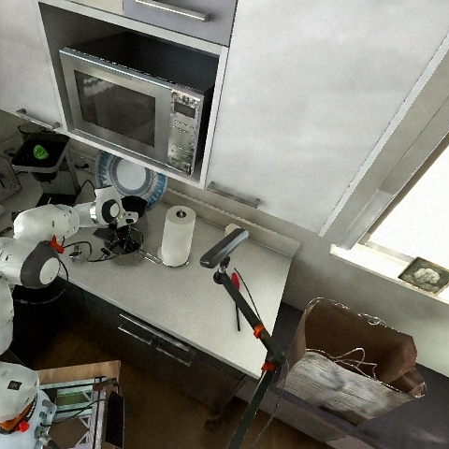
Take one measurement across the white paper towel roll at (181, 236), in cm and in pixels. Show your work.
True size ~ 12.2 cm
Opposite edges: (163, 232), (191, 239)
Size in the image = sqrt((191 - 163)**2 + (239 - 232)**2) = 29 px
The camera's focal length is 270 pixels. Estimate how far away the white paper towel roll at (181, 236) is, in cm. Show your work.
Distance = focal length * true size / size in the image = 270 * 12.2 / 29 = 113.6 cm
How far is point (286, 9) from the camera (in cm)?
55.1
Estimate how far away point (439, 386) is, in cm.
152.7
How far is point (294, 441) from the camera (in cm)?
164.9
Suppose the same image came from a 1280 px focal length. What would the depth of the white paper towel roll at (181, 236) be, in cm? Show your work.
Distance = focal length * true size / size in the image = 1280 * 12.2 / 29 = 538.5 cm
